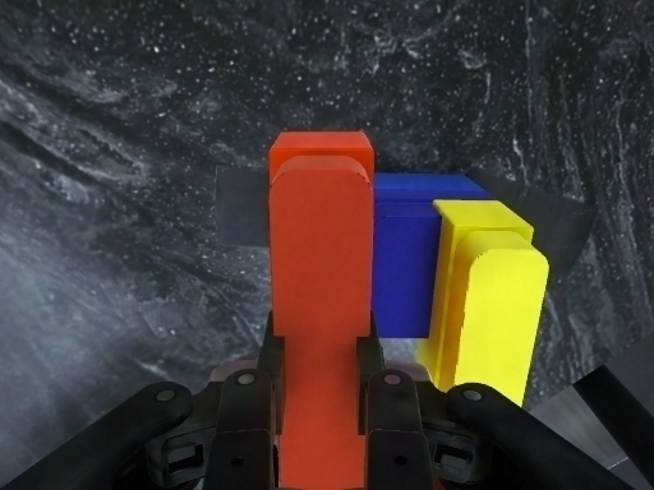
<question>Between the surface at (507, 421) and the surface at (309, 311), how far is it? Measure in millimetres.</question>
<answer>about 60 mm</answer>
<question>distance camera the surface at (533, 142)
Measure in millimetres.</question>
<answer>about 272 mm</answer>
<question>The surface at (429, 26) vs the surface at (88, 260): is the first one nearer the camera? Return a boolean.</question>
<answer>true</answer>
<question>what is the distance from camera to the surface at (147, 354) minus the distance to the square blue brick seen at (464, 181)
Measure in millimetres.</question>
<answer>about 58 mm</answer>
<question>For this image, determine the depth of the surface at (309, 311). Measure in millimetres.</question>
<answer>about 141 mm</answer>
